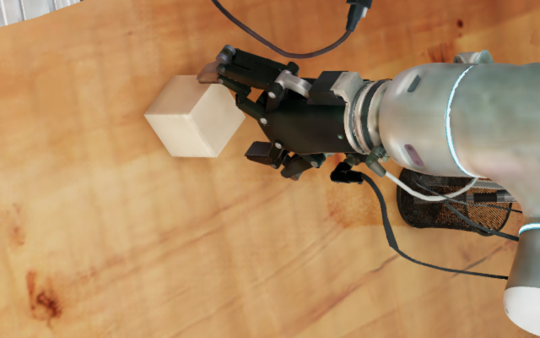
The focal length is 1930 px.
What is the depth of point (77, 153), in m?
1.854
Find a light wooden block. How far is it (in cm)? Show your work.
Pixel: (191, 116)
Edge pixels: (160, 92), (226, 143)
Size in pixels = √((226 − 160)² + (143 − 92)²) = 83 px
Actual size ≈ 8.6 cm
Distance = focal length × actual size / size in pixels = 1930 × 8.6 / 83 = 200.0 cm
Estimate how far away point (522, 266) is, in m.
1.679
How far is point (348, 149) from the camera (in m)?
1.781
